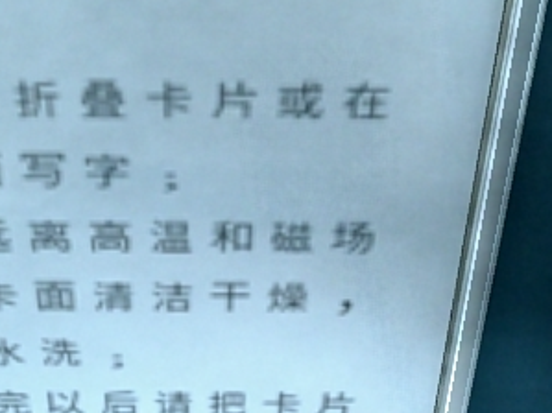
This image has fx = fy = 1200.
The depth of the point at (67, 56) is 3.0 inches.
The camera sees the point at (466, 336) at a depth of 3.6 inches.
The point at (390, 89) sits 3.1 inches from the camera.
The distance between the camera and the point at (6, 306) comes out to 3.5 inches.
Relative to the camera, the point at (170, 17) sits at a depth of 2.9 inches.
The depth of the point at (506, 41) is 3.0 inches.
